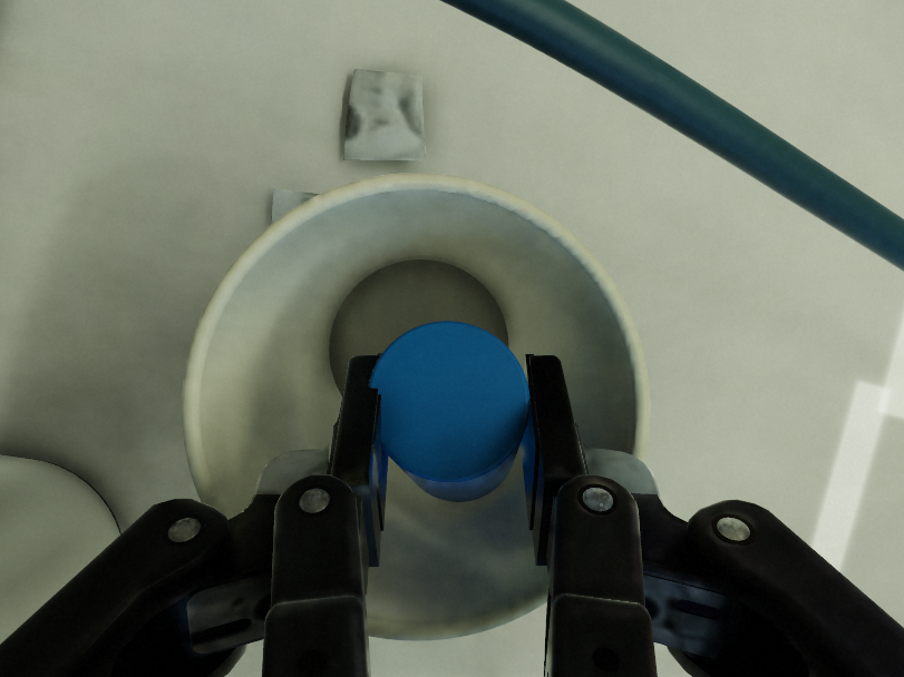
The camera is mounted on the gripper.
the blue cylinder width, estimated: 3.5 cm
